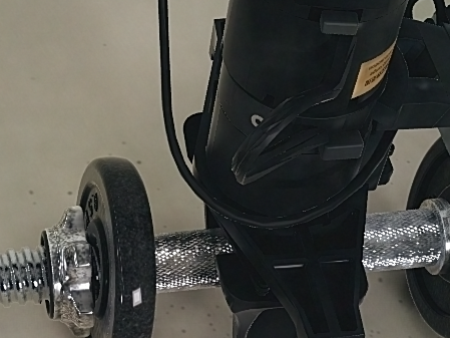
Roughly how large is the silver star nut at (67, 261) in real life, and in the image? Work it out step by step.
Real size ≈ 5.2 cm
Edge pixels: (63, 211), (73, 334)
Size in pixels = √((73 - 63)² + (334 - 211)²) = 123 px
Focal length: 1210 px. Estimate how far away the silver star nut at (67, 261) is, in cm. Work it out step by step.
Depth = focal length × real size / size in pixels = 1210 × 5.2 / 123 = 51.2 cm
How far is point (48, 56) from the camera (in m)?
0.664
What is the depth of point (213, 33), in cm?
51.3
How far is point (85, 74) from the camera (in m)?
0.655
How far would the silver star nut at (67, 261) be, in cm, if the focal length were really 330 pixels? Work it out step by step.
Depth = focal length × real size / size in pixels = 330 × 5.2 / 123 = 14.0 cm
